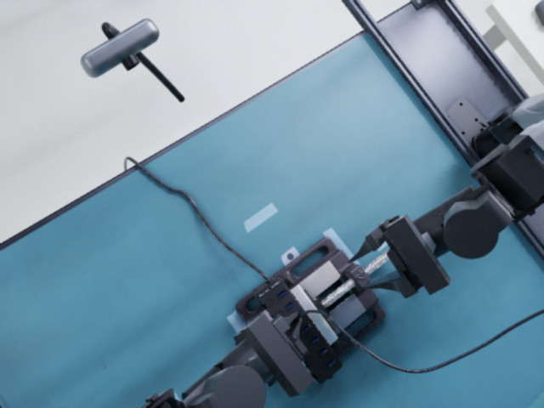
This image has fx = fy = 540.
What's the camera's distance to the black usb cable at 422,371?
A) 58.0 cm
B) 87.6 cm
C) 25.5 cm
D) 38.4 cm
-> A)
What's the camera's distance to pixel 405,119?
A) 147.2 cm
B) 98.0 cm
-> B)
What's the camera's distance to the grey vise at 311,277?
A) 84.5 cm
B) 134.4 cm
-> A)
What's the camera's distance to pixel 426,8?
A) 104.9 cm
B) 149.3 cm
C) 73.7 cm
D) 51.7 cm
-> A)
